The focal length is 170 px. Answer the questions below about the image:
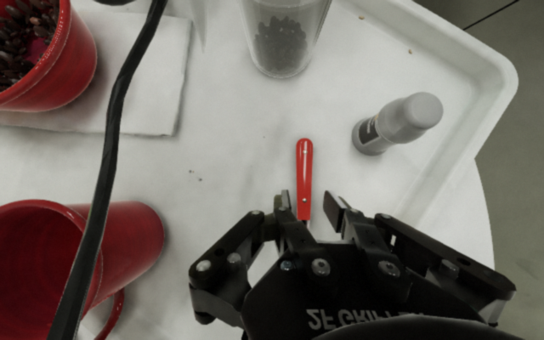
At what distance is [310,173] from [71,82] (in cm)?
25.5

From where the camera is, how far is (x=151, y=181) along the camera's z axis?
19.0 centimetres

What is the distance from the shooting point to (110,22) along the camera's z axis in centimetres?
20.5

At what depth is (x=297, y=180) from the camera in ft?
0.593

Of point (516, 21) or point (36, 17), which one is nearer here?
point (36, 17)

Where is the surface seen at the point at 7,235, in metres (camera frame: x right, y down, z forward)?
(-0.187, 0.046, 0.122)

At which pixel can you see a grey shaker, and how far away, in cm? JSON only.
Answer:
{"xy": [401, 129], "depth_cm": 13.4}

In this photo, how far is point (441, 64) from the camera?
0.200 metres

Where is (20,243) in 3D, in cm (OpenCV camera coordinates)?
(-19.0, 5.6, 13.1)

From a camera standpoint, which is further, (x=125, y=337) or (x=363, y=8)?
(x=363, y=8)

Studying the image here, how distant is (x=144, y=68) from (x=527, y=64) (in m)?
1.837

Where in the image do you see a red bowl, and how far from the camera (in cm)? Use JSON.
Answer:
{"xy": [57, 88], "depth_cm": 16.4}

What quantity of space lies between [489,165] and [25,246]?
1566 millimetres

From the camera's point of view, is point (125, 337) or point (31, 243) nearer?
point (31, 243)

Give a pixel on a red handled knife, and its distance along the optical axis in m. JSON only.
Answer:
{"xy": [305, 208], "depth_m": 0.176}

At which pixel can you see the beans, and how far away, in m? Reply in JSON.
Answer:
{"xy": [21, 68], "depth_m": 0.179}

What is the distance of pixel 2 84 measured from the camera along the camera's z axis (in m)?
0.186

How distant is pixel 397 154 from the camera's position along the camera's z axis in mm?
192

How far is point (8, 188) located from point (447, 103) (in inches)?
19.68

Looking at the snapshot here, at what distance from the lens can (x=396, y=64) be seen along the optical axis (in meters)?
0.202

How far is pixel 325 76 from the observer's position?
201mm
